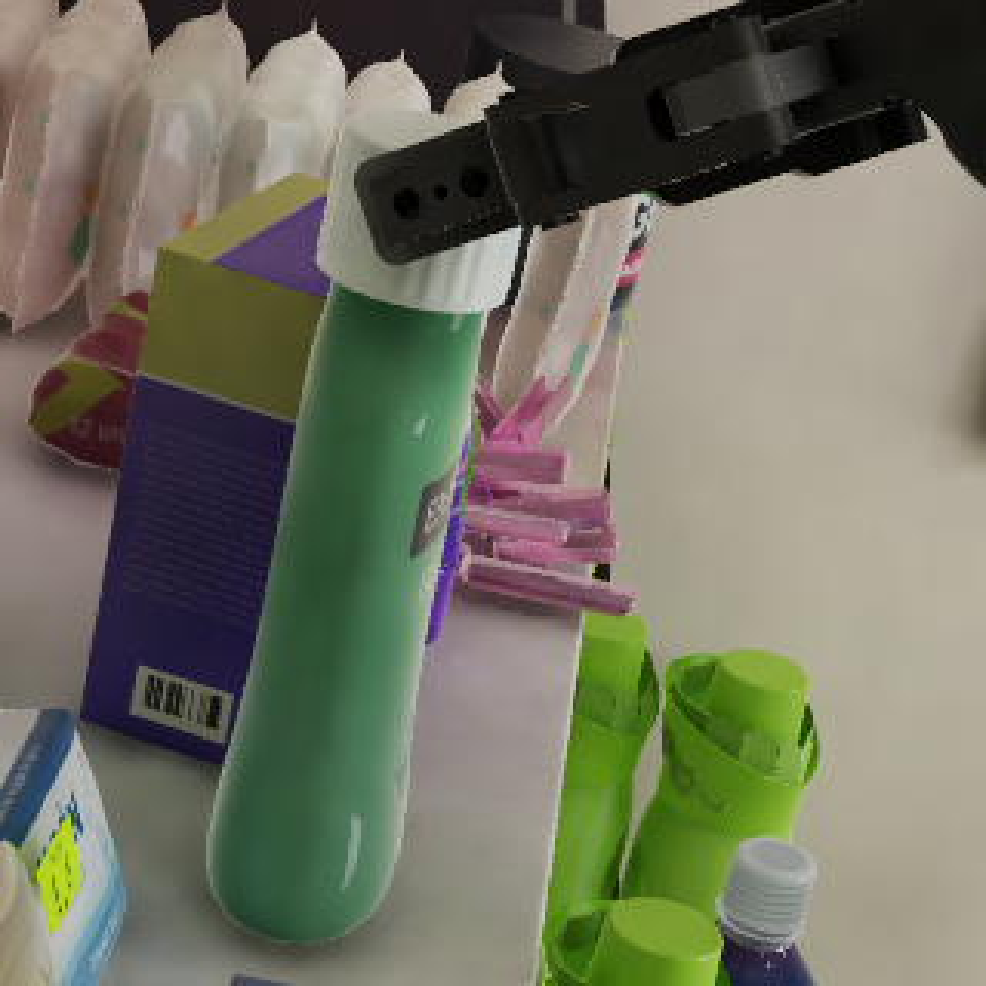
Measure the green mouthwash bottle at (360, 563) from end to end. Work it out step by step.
Actual size ≈ 14.4 cm
Edge pixels: (282, 942), (414, 308)
Size in pixels = √((414 - 282)² + (942 - 308)²) = 648 px
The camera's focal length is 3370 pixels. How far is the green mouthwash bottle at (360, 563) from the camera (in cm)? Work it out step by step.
Depth = focal length · actual size / size in pixels = 3370 · 14.4 / 648 = 74.9 cm
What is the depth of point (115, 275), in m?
1.051
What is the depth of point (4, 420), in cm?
98.9
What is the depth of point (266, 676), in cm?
73.2
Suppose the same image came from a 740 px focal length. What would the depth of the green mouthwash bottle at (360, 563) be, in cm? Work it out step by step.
Depth = focal length · actual size / size in pixels = 740 · 14.4 / 648 = 16.4 cm
